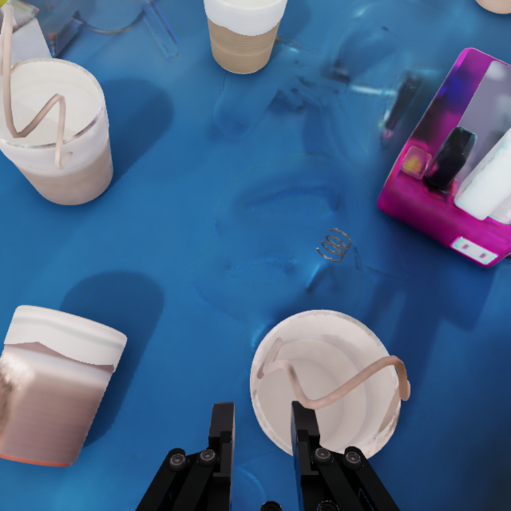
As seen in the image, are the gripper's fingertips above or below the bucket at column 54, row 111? below
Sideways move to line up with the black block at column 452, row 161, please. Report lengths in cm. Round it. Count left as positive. -13
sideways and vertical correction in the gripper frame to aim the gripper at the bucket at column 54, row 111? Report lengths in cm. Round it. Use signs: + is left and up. +14, +10
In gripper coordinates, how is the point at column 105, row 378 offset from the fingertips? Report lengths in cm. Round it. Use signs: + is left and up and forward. +8, -2, +5
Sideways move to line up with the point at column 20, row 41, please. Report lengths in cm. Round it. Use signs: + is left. +18
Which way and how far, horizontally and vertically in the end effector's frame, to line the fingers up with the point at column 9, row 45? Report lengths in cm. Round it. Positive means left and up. +12, +14
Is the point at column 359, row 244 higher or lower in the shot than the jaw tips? higher
